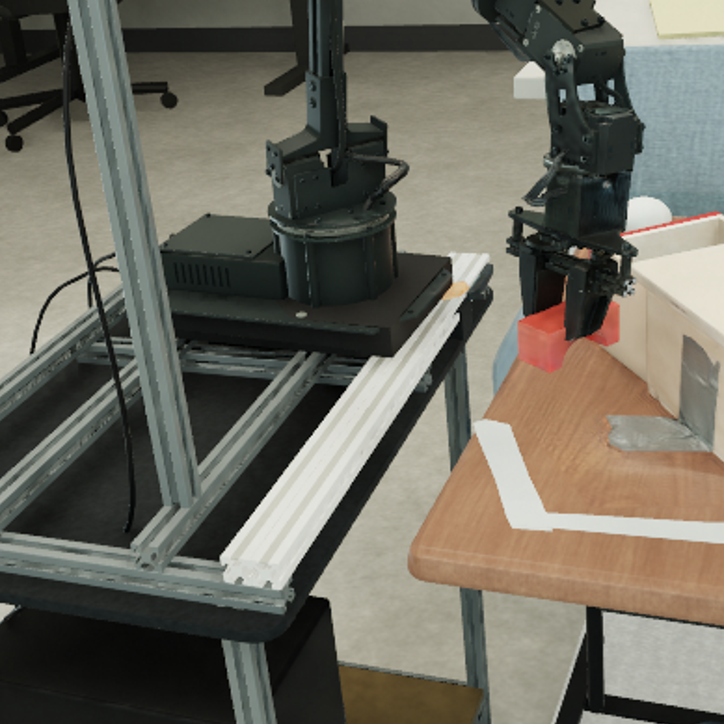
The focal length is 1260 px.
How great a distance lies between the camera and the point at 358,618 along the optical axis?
1.767m

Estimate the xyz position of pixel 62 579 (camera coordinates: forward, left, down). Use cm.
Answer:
(82.6, 19.4, 14.1)

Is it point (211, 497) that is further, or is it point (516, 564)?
point (211, 497)

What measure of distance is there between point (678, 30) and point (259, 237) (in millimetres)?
815

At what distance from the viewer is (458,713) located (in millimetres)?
1344

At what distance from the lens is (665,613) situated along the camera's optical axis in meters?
0.712

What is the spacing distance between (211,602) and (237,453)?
0.124 metres

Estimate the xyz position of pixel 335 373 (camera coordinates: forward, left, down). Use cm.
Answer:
(103.8, 2.1, 0.9)

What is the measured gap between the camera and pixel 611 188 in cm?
73.7

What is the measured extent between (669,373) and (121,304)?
0.517 m

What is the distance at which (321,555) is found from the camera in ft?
2.705

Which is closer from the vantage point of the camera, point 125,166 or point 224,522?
point 125,166

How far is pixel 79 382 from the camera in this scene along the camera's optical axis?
3.567ft

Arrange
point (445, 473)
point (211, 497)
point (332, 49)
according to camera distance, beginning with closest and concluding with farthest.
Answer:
1. point (211, 497)
2. point (332, 49)
3. point (445, 473)

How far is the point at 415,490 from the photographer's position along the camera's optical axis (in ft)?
6.713

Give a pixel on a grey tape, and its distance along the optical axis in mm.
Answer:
[687, 432], 848 mm

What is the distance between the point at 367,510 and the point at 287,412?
1073mm

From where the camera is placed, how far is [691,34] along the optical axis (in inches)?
63.23
